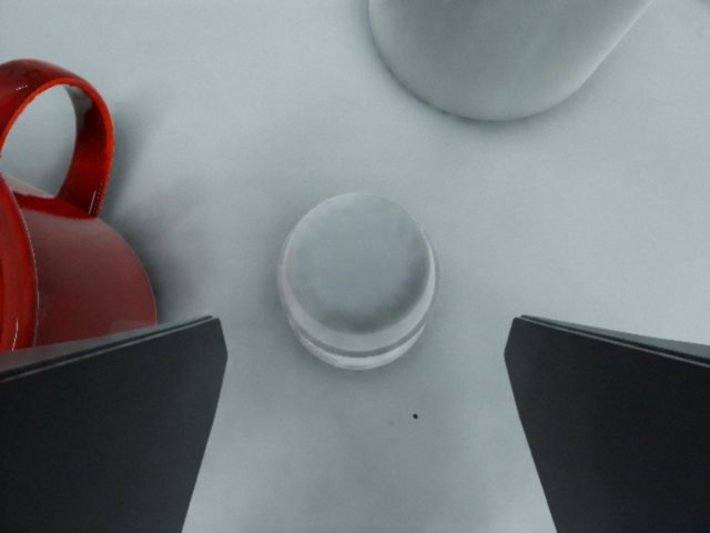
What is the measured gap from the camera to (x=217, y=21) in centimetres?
19.1

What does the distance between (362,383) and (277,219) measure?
59 mm

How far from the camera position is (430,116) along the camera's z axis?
0.611 feet

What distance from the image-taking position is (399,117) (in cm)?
18.6

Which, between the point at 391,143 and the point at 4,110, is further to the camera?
the point at 391,143

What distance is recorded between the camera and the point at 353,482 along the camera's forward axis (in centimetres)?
16.9

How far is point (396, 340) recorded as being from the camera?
12.2 centimetres

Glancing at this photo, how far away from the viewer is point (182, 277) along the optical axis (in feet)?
0.584

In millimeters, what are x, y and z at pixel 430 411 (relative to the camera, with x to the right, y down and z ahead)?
(24, 45, 172)

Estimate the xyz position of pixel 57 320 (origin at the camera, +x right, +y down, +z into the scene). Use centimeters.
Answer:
(-6.1, 1.1, 11.4)

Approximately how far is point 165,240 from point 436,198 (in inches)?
3.51

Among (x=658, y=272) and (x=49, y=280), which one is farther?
(x=658, y=272)

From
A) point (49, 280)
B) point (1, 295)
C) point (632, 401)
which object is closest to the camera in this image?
point (632, 401)

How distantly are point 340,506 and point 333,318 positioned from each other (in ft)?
0.294

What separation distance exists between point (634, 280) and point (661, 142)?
0.158ft

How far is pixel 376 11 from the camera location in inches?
6.78

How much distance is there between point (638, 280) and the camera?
17.8cm
